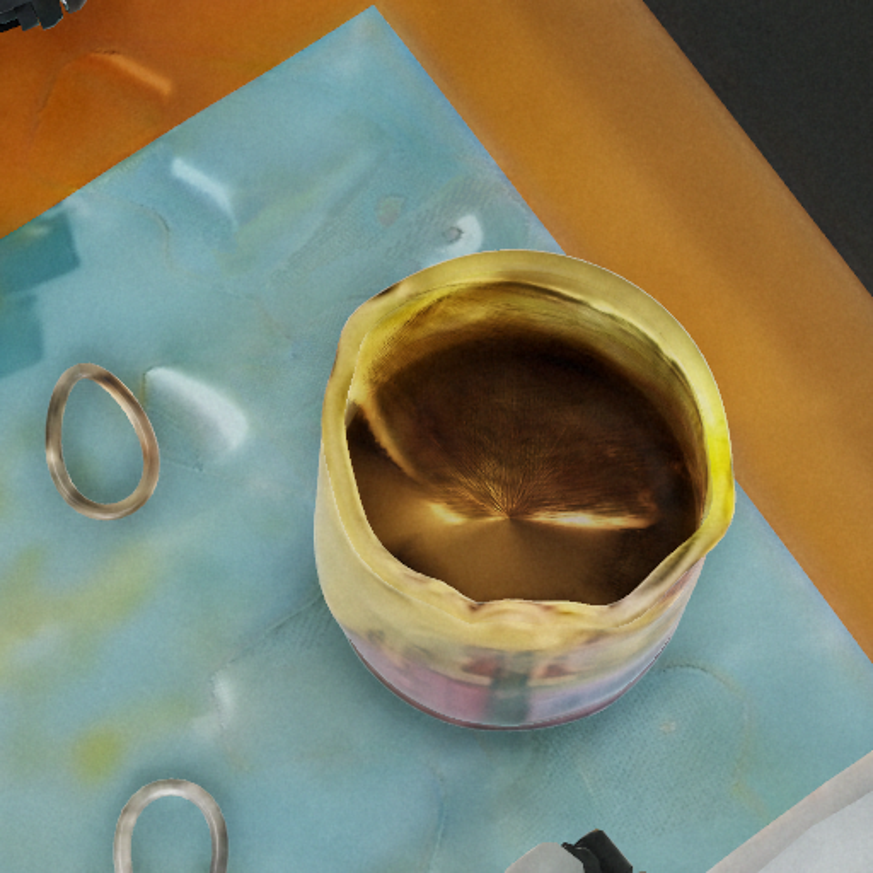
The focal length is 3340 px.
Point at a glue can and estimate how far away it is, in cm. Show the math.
Location: (595, 432)
Edges: (317, 490), (734, 490)
Span in pixels = 734 - 317 = 417 px
True span ~ 6.7 cm
Depth = focal length * true span / span in pixels = 3340 * 6.7 / 417 = 53.7 cm
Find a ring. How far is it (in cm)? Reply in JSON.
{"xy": [176, 790], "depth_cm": 58.7}
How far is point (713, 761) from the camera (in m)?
0.595
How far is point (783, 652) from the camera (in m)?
0.602
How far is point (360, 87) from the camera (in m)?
0.633
